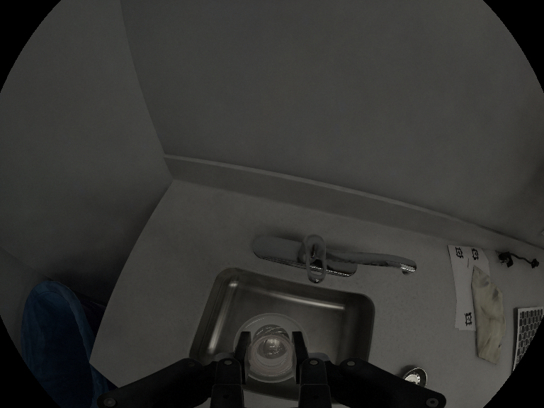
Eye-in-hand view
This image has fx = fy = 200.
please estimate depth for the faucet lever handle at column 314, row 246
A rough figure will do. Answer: 0.37 metres.
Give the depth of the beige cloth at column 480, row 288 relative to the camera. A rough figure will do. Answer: 0.35 metres.
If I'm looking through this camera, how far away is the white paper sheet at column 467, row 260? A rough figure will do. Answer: 0.43 metres.
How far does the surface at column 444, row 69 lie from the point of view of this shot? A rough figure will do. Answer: 0.19 metres.
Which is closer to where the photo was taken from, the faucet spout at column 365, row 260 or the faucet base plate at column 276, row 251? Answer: The faucet spout.
